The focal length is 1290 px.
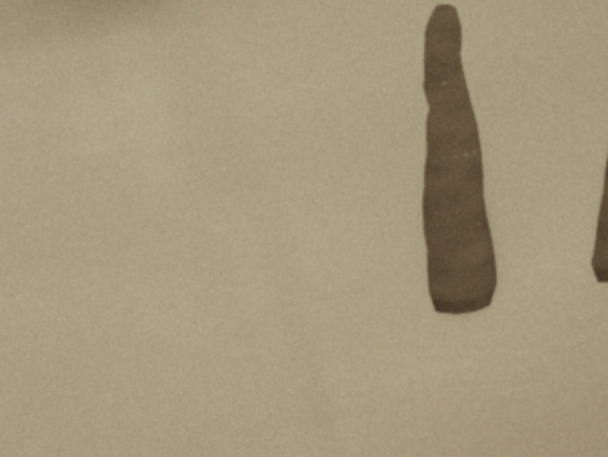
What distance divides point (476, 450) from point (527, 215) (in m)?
0.27

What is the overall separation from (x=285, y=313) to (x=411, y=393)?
0.441ft

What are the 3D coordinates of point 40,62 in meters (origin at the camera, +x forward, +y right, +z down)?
(0.557, -0.114, -0.072)

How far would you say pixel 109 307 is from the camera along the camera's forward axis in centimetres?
70.9

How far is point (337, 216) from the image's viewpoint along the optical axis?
673 mm

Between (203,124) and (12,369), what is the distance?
22.7cm

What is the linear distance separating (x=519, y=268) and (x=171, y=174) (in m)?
0.22

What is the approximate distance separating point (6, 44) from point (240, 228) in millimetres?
174

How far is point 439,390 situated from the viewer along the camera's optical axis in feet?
2.73

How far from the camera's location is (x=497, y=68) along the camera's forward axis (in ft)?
1.97

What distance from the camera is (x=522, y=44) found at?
0.59 m

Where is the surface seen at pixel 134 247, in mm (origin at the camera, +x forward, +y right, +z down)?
(669, -88, 10)

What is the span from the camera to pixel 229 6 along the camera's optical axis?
0.55 metres

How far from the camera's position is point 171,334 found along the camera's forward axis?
2.421 ft

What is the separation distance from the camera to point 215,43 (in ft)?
1.85

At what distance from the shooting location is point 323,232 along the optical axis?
683 mm

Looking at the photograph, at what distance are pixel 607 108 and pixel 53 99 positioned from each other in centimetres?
26.7

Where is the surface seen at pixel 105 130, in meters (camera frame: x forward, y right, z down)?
(0.596, -0.092, -0.046)
